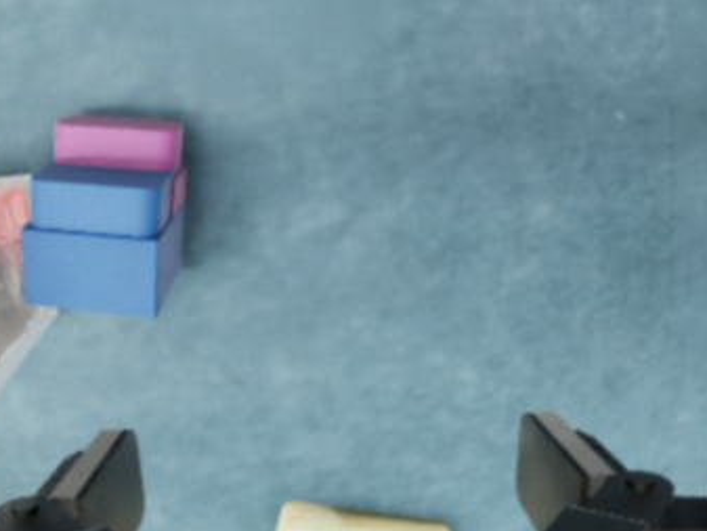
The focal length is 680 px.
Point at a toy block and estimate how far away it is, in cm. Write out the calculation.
Location: (112, 236)
Edges: (101, 312), (103, 168)
Apparent span = √((103 − 101)² + (312 − 168)²) = 144 px
Real span ≈ 6.4 cm
Distance = focal length × real span ÷ apparent span = 680 × 6.4 ÷ 144 = 30.2 cm
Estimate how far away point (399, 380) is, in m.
0.376
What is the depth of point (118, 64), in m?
0.306
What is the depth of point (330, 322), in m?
0.362
